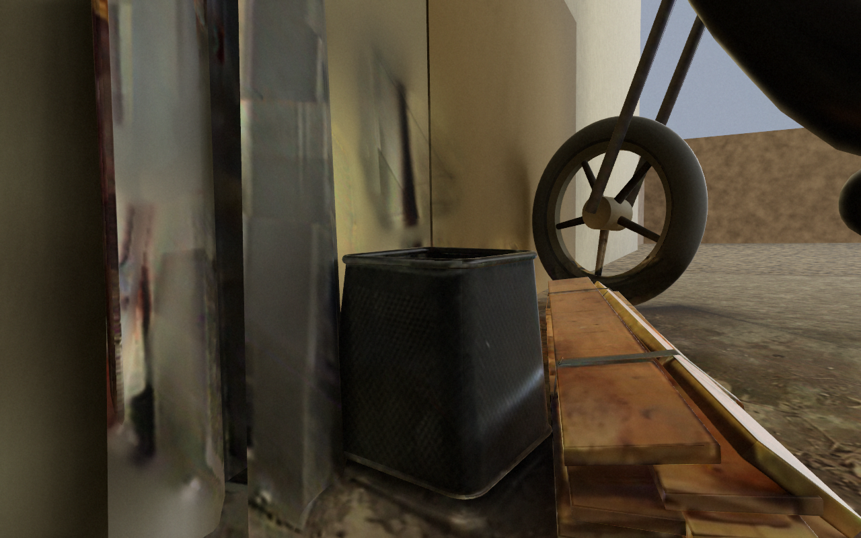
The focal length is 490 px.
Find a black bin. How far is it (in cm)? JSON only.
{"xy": [422, 419], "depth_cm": 41.2}
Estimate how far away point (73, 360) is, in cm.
39.8
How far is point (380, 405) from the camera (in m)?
0.438
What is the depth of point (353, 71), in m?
0.732
